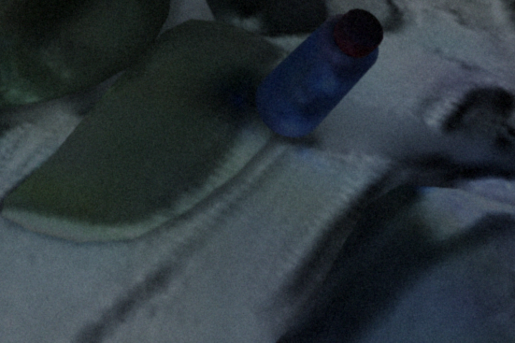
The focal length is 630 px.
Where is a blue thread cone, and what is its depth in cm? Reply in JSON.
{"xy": [313, 64], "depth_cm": 37.2}
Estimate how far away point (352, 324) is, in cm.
37.9
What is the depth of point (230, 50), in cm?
45.9
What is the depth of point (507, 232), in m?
0.43
